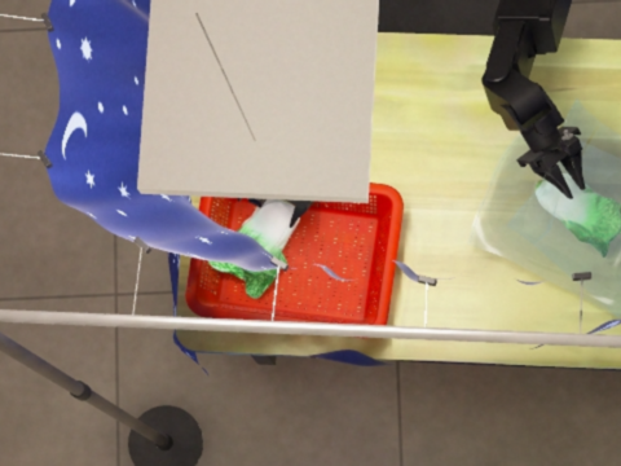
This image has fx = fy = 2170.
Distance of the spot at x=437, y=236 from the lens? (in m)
3.89 metres

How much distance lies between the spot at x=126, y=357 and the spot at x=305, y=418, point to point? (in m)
0.41 metres

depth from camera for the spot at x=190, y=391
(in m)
4.63 metres

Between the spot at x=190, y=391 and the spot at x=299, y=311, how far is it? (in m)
0.81 metres

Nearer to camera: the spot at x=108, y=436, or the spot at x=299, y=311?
the spot at x=299, y=311

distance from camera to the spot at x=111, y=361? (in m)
4.66 metres

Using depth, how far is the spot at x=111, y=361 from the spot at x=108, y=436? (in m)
0.16 metres

